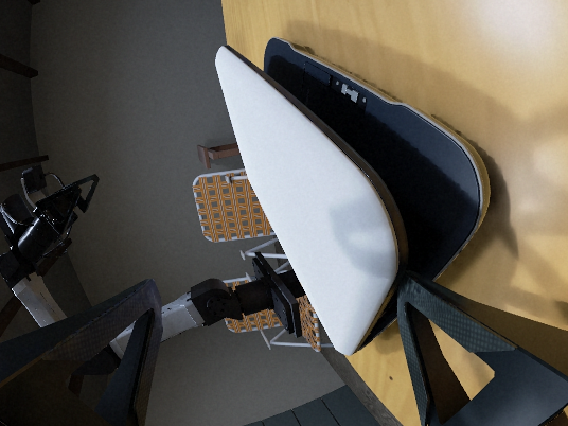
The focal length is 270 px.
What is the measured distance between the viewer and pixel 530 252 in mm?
85

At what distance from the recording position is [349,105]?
157 mm

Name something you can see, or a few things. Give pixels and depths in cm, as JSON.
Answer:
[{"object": "laptop screen", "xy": [402, 252], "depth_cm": 8.0}, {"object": "folding chair", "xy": [217, 184], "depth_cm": 163.6}]

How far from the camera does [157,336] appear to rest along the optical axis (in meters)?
0.088

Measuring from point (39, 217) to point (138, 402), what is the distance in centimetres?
43.0

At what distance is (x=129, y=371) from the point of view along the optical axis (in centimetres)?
7.3

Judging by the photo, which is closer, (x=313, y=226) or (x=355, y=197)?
(x=355, y=197)

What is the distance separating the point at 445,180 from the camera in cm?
10.5

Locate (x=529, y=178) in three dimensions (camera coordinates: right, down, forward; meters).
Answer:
(0.105, -0.013, 0.080)

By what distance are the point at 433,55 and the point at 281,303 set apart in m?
0.409

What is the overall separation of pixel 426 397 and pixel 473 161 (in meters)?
0.090

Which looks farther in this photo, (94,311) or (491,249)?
(491,249)

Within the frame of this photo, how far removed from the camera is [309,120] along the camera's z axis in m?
0.106

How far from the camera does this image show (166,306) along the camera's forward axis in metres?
0.453

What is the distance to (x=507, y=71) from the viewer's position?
7.4 centimetres

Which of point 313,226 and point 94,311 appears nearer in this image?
point 94,311

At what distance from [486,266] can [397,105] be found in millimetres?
96

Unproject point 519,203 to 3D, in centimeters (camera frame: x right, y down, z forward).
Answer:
(10.5, -0.2, 8.7)
